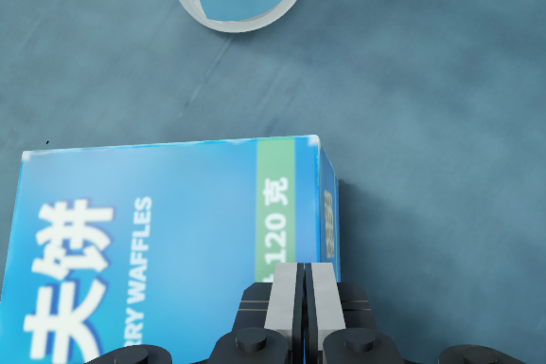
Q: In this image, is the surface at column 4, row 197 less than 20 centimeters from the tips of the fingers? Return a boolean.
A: True
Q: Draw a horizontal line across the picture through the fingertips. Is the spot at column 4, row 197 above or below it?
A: Above
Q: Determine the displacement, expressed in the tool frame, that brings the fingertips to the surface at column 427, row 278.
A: Right: 4.4 centimeters, down: 1.6 centimeters, forward: 6.0 centimeters
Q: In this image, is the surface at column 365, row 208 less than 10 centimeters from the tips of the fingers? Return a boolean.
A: True
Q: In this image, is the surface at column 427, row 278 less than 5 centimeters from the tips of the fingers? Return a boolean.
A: False
